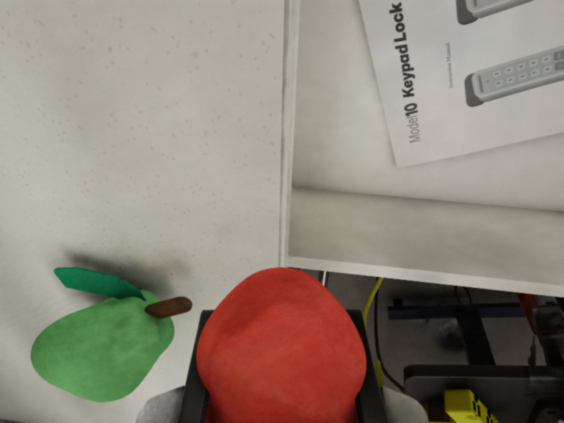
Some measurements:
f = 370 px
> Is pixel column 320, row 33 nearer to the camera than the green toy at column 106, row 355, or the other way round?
the green toy at column 106, row 355
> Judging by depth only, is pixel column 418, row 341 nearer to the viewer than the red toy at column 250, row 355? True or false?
False.
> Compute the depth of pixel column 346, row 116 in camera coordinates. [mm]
313 mm from the camera.
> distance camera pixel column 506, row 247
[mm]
Maybe 312 mm.
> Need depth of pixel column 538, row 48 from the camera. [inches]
10.2 in.
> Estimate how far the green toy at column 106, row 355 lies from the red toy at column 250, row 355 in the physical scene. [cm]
~13.8 cm
